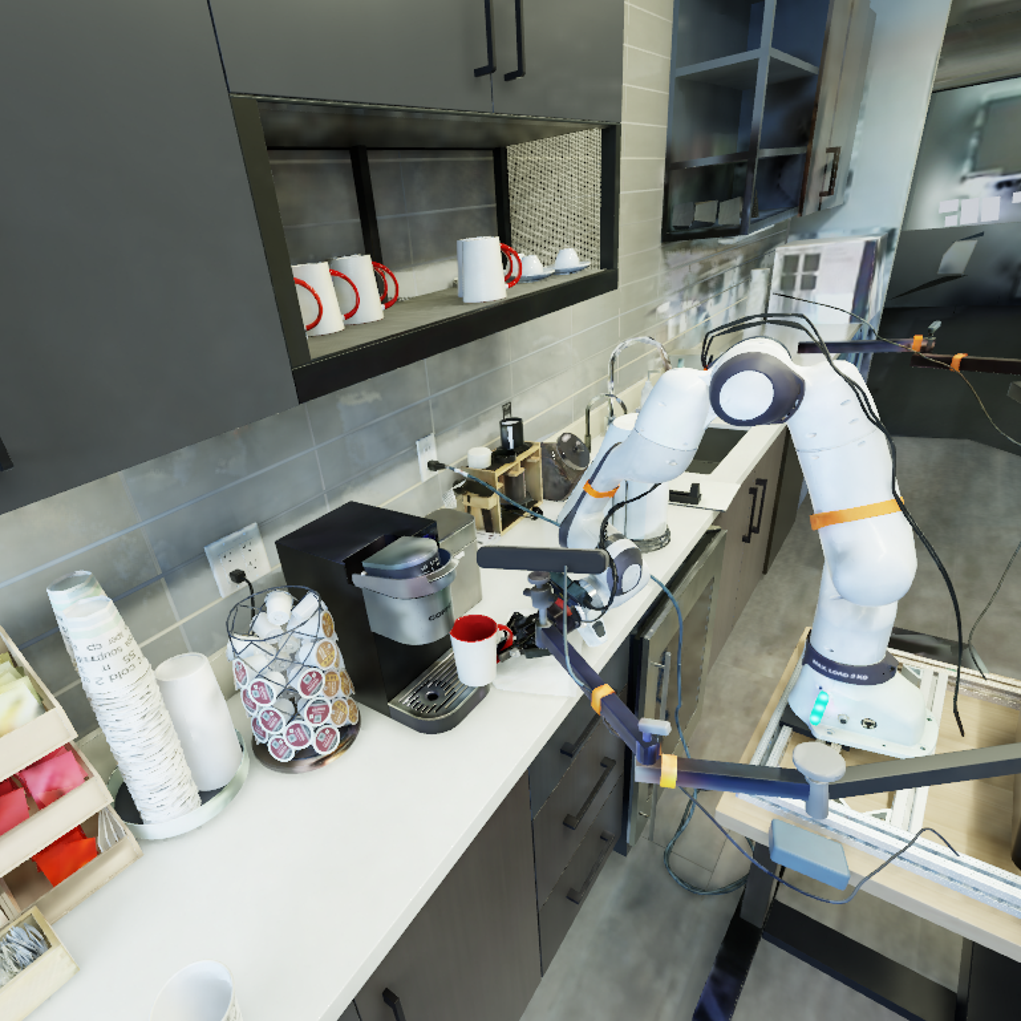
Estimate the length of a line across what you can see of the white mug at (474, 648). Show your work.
Actual span ≈ 13.1 cm
Edges: (459, 679), (491, 618)
Span in the image = √((491 - 459)² + (679 - 618)²) = 69 px
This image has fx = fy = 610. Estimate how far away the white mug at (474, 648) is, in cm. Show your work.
Depth = focal length × actual span / span in the image = 610 × 13.1 / 69 = 115.8 cm
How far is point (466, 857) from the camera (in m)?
0.96
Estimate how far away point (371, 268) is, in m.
1.11
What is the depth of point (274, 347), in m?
0.79
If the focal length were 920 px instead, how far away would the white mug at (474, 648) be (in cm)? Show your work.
Depth = focal length × actual span / span in the image = 920 × 13.1 / 69 = 174.7 cm
